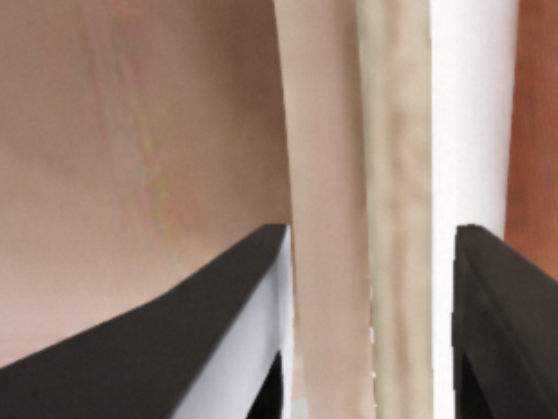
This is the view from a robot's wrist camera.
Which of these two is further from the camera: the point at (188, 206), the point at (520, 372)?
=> the point at (188, 206)
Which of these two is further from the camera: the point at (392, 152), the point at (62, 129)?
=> the point at (62, 129)
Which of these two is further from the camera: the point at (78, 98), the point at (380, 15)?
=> the point at (78, 98)
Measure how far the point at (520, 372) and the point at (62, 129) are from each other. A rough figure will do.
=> 0.24 m
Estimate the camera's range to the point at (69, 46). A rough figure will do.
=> 0.31 m
